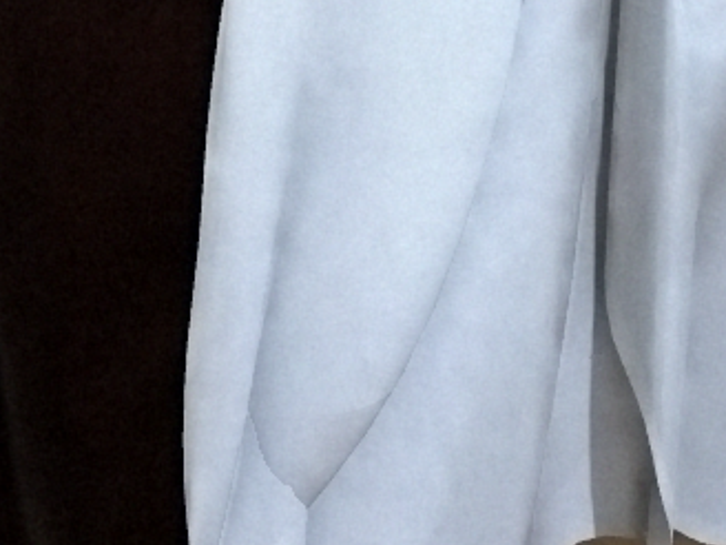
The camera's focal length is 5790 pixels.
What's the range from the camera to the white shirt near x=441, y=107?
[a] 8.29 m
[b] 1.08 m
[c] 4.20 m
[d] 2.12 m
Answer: [d] 2.12 m
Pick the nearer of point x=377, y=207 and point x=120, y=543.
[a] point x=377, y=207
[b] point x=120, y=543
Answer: [a] point x=377, y=207
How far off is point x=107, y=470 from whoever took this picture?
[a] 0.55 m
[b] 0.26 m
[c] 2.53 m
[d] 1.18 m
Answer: [c] 2.53 m
